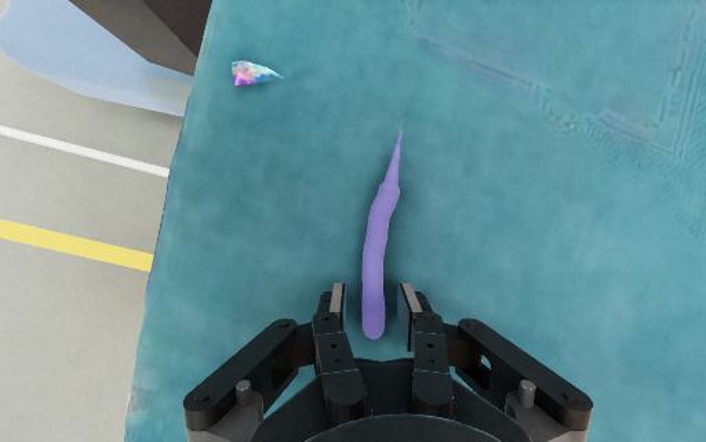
Q: What is the true 3D distance from the purple strip seen at (370, 290) to the small colourful triangle seen at (240, 75)?
A: Somewhere around 15.0 centimetres.
Q: For this image, determine the depth of the spot at (393, 387).
A: About 12.1 centimetres.
Q: What's the camera's distance to the small colourful triangle seen at (240, 75)?
A: The depth is 21.2 centimetres.
Q: Need depth of the purple strip seen at (370, 290) from the camera.
A: Its depth is about 20.4 centimetres.
